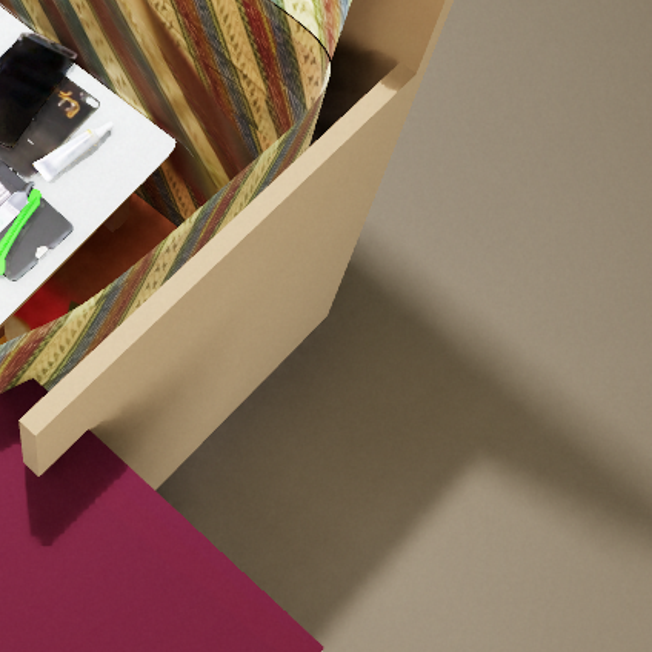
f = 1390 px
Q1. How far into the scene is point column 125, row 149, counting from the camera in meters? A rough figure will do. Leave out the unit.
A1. 1.7

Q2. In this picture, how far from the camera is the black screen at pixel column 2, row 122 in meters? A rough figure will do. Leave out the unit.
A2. 1.7

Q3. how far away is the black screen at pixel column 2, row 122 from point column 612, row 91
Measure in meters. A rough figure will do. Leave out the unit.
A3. 1.0

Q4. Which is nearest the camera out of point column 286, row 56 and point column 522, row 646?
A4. point column 286, row 56

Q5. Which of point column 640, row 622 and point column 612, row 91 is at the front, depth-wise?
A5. point column 640, row 622

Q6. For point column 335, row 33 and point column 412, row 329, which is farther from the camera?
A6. point column 412, row 329

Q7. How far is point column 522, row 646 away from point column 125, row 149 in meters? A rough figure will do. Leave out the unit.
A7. 0.8

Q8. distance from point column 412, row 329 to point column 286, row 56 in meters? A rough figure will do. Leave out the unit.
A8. 0.6

